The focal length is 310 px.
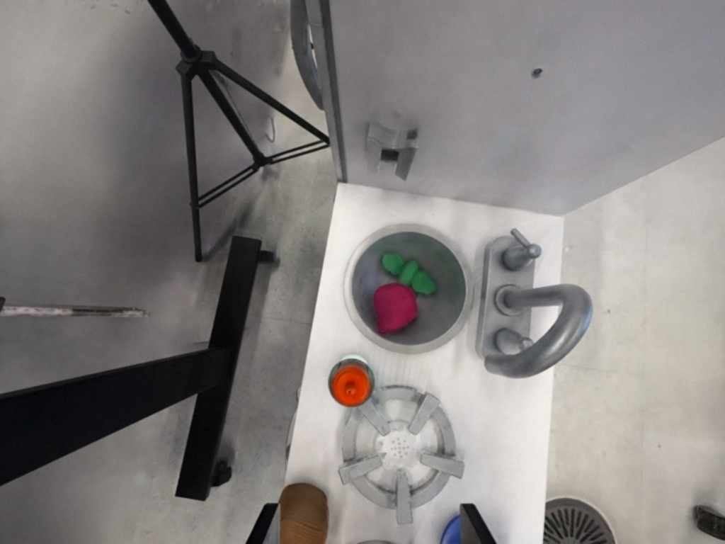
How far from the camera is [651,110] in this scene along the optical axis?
0.691ft

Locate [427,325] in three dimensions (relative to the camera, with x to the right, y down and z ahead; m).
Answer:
(0.088, 0.073, 0.417)

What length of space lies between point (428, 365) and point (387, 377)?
2.05 inches

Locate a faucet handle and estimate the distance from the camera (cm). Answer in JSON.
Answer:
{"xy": [522, 253], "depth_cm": 34.3}

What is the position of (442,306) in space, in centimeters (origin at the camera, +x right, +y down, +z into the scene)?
(11.1, 4.7, 42.1)

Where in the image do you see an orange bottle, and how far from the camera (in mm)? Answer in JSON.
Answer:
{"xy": [343, 389], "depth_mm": 279}

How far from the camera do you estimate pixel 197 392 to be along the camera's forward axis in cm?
58.4

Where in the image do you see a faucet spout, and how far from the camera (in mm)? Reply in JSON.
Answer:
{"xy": [571, 295], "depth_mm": 238}

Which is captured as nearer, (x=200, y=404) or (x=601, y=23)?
(x=601, y=23)

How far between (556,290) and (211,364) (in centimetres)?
61.9

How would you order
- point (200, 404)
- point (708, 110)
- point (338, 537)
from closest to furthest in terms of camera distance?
1. point (708, 110)
2. point (338, 537)
3. point (200, 404)

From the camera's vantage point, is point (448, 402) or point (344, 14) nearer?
point (344, 14)

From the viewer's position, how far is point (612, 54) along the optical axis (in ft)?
0.576

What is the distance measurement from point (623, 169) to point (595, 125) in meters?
0.083

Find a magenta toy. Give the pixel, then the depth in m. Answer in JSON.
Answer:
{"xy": [403, 311], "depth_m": 0.394}

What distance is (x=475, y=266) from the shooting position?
39.1cm

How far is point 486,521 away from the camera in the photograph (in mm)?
349

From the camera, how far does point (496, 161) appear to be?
11.92 inches

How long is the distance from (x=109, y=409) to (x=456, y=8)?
52.1cm

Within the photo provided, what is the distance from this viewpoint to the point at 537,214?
0.402 m

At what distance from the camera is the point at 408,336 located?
40.6cm
